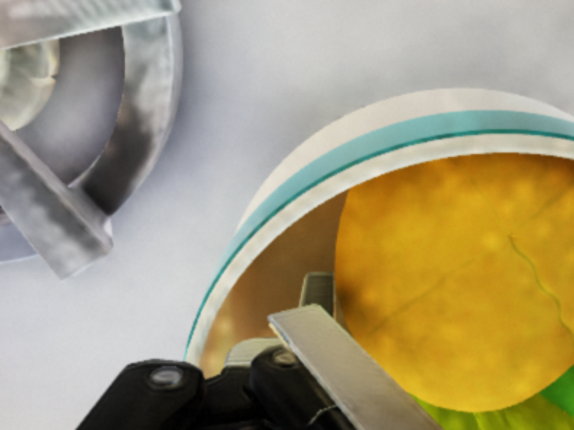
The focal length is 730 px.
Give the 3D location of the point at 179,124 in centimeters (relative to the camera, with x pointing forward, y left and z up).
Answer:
(21.8, 3.1, 2.7)

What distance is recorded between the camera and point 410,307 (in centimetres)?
13.7

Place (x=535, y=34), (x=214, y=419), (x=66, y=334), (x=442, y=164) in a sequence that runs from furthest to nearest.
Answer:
(x=66, y=334)
(x=535, y=34)
(x=442, y=164)
(x=214, y=419)

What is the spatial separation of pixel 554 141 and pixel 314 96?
0.320ft

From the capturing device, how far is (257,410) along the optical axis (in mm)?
115

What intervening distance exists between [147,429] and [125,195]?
0.397 feet

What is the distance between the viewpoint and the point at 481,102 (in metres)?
0.156

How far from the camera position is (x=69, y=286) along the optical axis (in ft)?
0.789

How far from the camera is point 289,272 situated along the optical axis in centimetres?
20.2

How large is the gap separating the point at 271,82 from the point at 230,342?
74mm

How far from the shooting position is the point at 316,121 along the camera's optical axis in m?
0.214

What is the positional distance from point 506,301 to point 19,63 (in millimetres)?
146

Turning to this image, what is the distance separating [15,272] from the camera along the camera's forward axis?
0.240m

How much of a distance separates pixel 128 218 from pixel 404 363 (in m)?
0.116

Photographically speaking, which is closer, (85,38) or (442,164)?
(442,164)

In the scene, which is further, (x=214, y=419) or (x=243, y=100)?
(x=243, y=100)

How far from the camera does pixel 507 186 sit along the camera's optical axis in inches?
5.08

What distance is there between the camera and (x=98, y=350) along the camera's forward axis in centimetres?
24.9

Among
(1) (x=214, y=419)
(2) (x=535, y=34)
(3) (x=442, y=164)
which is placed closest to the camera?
(1) (x=214, y=419)

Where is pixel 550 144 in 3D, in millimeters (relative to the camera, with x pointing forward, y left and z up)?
(124, -46, 12)

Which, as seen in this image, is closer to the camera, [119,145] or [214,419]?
[214,419]

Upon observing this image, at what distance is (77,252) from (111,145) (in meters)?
0.031

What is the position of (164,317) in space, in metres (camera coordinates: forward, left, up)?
(0.243, 0.040, -0.033)
